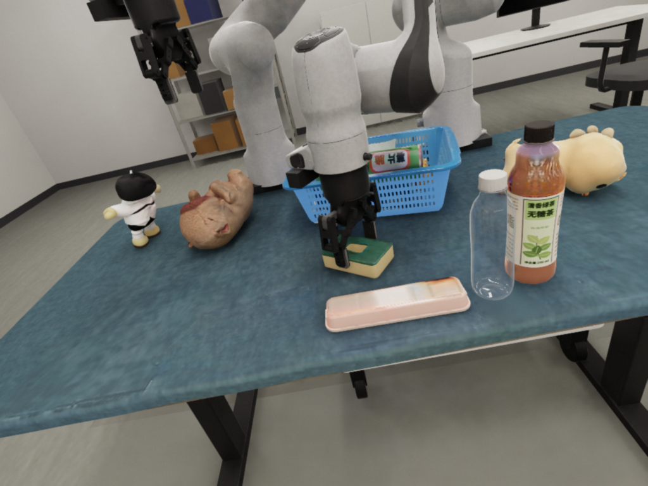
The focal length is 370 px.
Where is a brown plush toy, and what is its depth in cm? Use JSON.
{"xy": [226, 209], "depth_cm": 77.6}
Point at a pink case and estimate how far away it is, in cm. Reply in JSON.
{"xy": [354, 305], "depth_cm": 51.7}
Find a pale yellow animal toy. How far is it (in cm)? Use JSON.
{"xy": [584, 166], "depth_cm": 63.2}
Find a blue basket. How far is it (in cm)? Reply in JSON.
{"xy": [447, 154], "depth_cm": 75.2}
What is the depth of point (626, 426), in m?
1.011
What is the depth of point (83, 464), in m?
1.280
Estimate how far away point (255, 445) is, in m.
1.204
